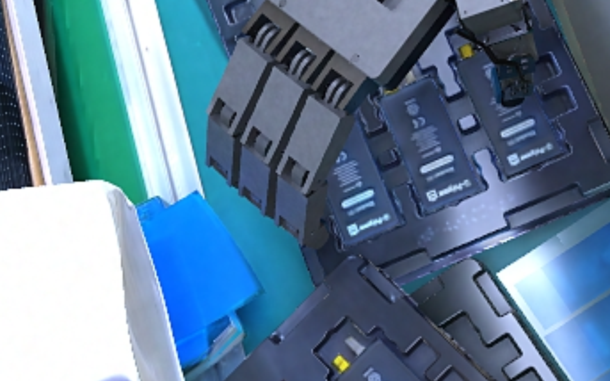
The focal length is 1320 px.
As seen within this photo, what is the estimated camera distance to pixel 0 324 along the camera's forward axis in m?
0.643

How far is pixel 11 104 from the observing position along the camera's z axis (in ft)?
2.654

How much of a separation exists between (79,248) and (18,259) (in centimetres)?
3.3

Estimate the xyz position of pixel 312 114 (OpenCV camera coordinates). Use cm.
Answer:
(0.4, -4.7, 82.9)

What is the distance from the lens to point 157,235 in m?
0.974

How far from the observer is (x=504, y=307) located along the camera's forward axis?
925mm

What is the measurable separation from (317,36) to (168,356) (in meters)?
0.225

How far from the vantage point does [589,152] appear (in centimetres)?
93.6

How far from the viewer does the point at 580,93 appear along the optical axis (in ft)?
3.116

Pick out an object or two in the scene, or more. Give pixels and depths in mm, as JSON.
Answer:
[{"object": "blue film", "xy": [568, 283], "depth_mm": 931}]

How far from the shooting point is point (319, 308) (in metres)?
0.932

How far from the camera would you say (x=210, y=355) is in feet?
3.119

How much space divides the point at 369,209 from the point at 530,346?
15.4 centimetres

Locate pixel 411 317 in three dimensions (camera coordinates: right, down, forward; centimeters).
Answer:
(7.3, 8.8, 91.4)

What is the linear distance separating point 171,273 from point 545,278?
0.877 ft
